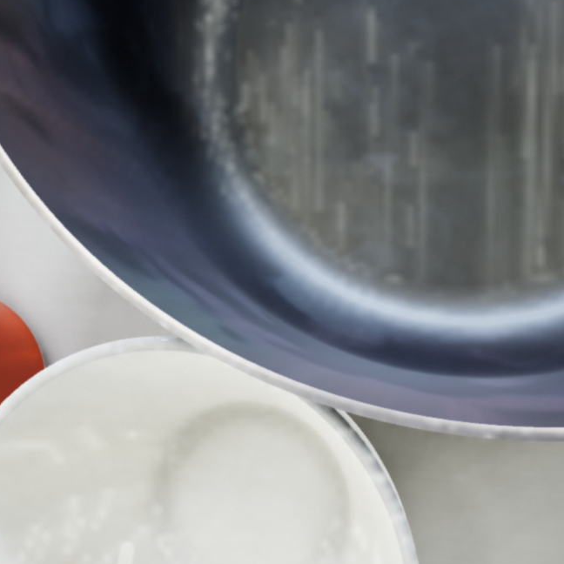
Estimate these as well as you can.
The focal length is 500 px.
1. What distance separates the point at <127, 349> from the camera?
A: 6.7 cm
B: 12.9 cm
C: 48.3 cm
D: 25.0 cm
B
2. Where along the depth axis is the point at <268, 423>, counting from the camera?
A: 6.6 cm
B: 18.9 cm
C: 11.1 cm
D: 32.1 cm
B
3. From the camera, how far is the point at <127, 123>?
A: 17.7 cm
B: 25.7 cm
A
